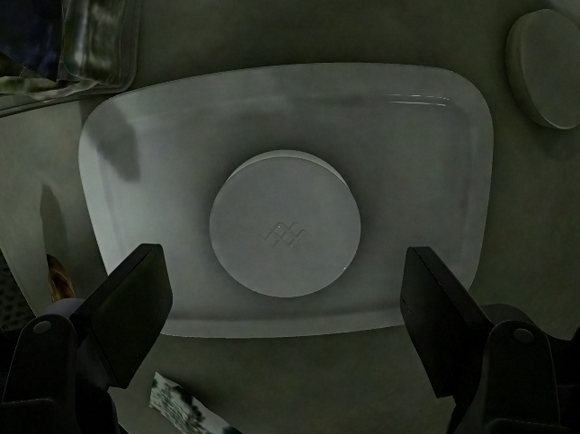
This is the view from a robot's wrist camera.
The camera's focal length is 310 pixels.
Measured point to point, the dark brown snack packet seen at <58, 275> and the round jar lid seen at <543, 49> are 10.3 inches apart.
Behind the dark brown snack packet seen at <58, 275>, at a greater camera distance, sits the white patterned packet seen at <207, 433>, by 1.8 inches.
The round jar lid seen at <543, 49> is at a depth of 3.7 inches.
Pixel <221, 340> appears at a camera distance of 6.6 inches.
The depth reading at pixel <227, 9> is 4.3 inches.
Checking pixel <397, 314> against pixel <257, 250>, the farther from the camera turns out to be pixel <397, 314>.
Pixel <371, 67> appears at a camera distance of 3.5 inches.
